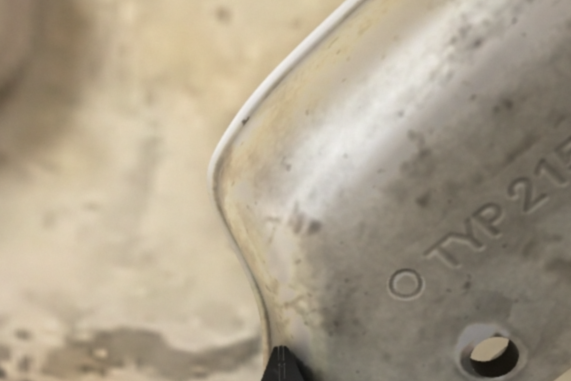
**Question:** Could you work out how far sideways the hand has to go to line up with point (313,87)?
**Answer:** Right by 7 millimeters.

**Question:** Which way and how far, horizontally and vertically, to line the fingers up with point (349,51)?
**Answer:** Right by 15 millimeters and up by 79 millimeters.

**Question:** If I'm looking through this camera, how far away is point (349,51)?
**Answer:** 133 millimeters.

